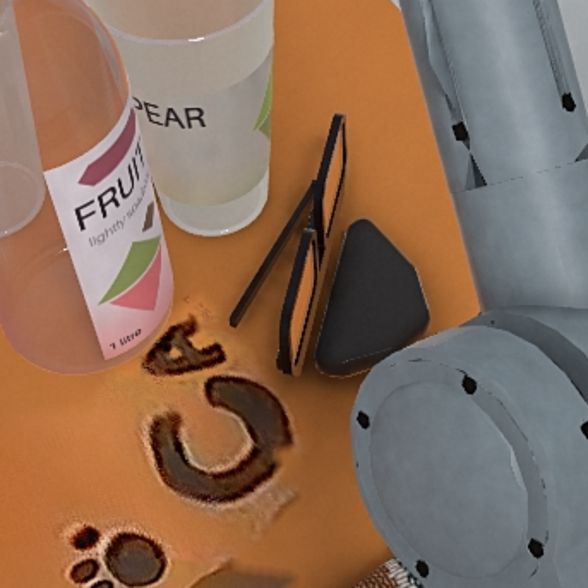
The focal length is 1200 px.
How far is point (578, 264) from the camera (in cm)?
23.9
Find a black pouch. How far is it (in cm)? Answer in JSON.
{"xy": [367, 321], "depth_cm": 57.0}
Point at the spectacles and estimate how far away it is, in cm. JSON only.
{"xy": [312, 244], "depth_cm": 56.2}
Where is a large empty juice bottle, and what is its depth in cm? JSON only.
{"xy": [69, 167], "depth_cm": 45.9}
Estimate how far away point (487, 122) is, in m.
0.238
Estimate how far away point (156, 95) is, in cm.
52.5
